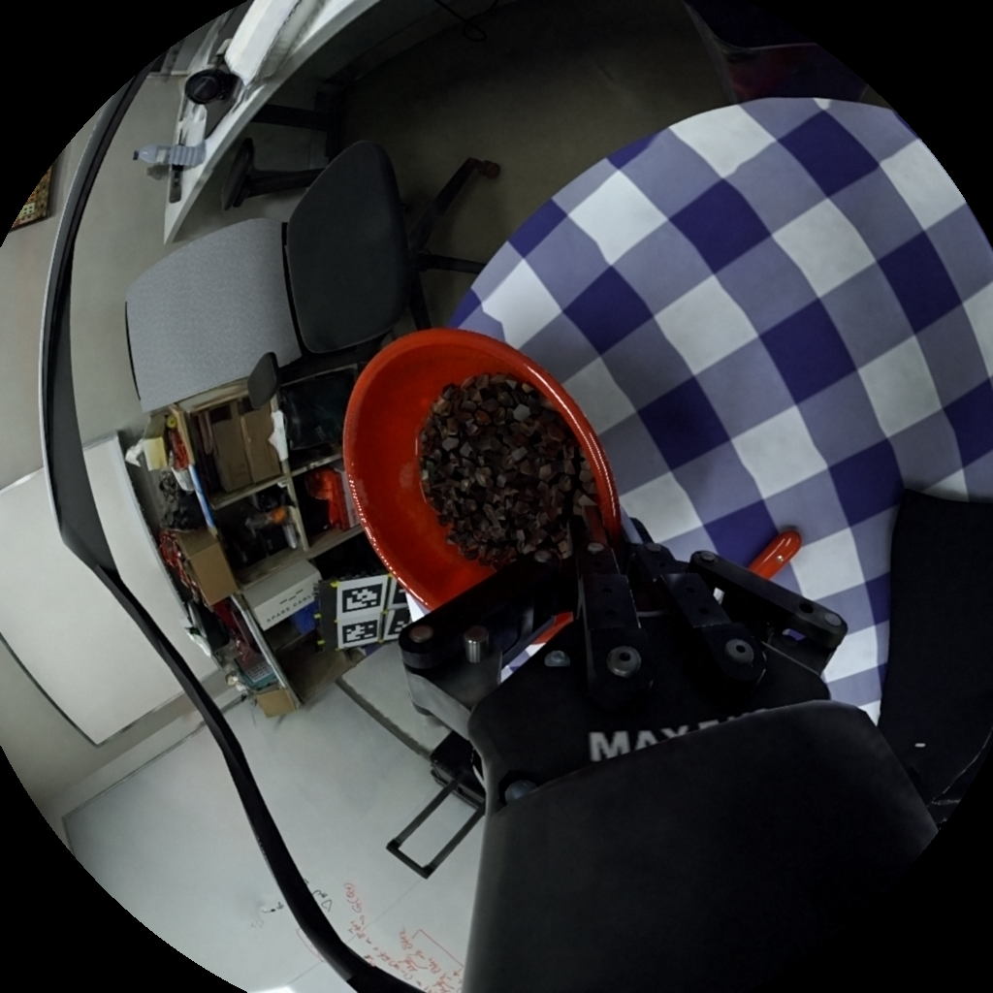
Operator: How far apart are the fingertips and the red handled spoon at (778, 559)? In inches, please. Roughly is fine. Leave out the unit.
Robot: 5
